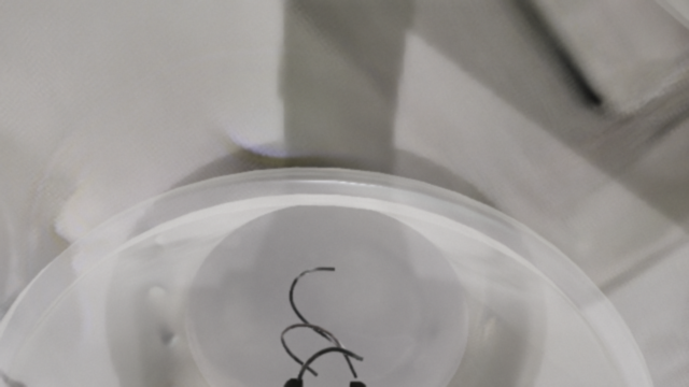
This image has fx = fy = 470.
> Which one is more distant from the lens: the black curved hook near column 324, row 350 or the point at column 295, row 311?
point at column 295, row 311
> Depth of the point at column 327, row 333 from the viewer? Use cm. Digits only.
12.0
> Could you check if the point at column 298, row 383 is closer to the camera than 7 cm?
No
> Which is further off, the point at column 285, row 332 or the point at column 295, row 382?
point at column 285, row 332
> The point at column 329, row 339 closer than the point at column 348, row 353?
No
